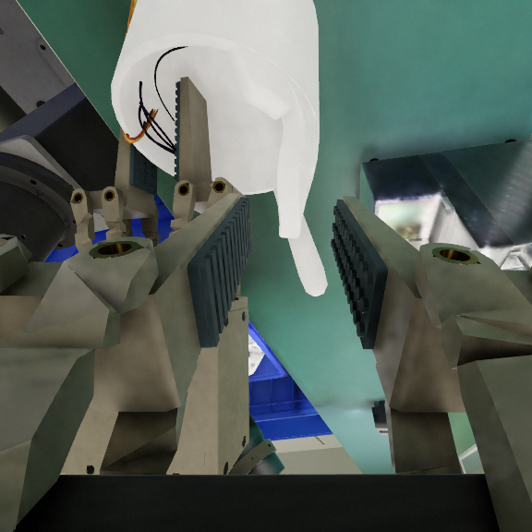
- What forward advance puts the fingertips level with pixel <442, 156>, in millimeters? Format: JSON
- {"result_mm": 197}
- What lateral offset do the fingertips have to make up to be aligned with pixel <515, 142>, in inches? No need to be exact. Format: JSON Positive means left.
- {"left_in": -9}
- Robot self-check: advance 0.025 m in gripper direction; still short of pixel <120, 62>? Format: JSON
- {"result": true}
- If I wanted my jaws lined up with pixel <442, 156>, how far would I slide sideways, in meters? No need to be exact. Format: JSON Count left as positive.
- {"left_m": -0.15}
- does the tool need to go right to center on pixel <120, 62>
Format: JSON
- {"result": false}
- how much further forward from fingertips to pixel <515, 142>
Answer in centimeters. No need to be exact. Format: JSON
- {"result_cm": 20}
